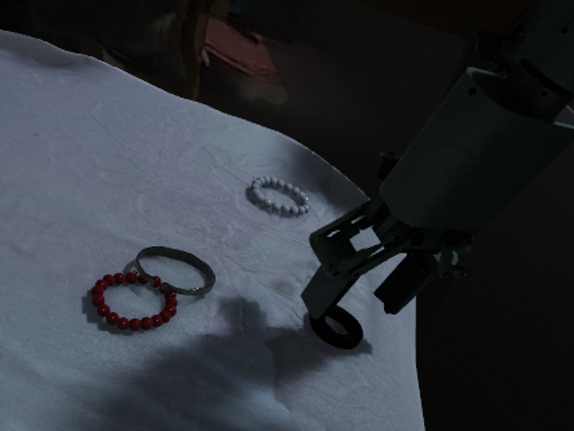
### Where along the depth axis is the thick dark ring at (353, 340), counting from the camera?
Around 52.1 cm

### quick q: the red bead bracelet at (111, 317) farther from cam than the light grey bead bracelet at (264, 200)?
No

### If I'm looking through this camera, how far away is point (76, 205)?
Around 57.8 cm

### Depth estimate for the metal cuff bangle at (212, 277), please.
Around 52.9 cm

### Estimate, in the real 3D scene, the distance from the metal cuff bangle at (212, 277) to the red bead bracelet at (111, 317).
Around 10.0 cm

### Where along the depth axis is point (400, 201), counting from the camera?
Around 42.8 cm

### Say which is nearer to the lens: point (395, 287) or point (15, 58).
Point (395, 287)

